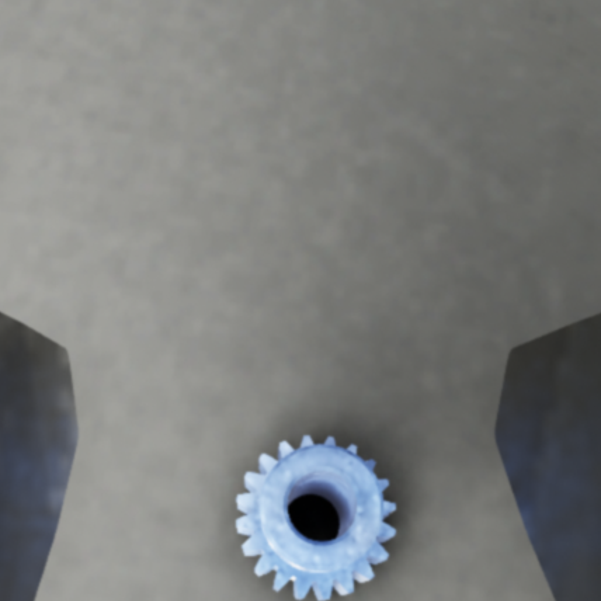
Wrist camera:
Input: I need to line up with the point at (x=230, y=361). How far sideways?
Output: Left: 7 millimetres.
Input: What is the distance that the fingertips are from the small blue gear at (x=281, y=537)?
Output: 29 millimetres.
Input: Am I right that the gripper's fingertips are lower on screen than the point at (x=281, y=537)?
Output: No.
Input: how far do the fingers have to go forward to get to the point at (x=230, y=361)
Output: 42 millimetres.
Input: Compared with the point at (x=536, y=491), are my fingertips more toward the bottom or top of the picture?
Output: Top.
